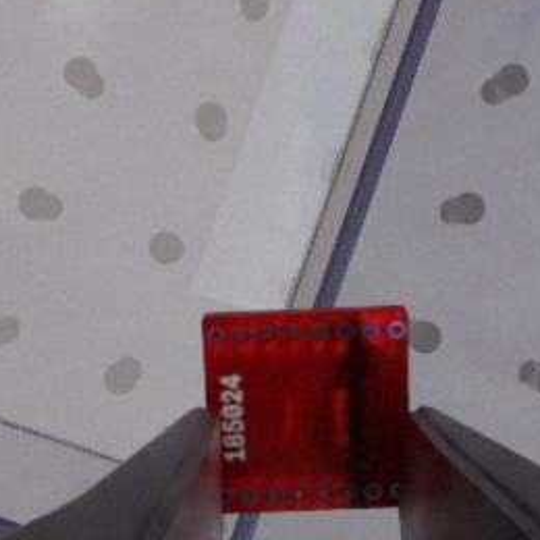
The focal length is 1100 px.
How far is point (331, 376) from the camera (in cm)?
10.5
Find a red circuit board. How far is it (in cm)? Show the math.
Location: (329, 370)
Opposite edges: (304, 309), (312, 510)
Size in the image = sqrt((312 - 304)^2 + (510 - 309)^2) = 201 px
Physical size ≈ 2.1 cm
Distance = focal length * physical size / size in the image = 1100 * 2.1 / 201 = 11.5 cm
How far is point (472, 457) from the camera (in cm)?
7.8
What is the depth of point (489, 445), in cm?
8.2
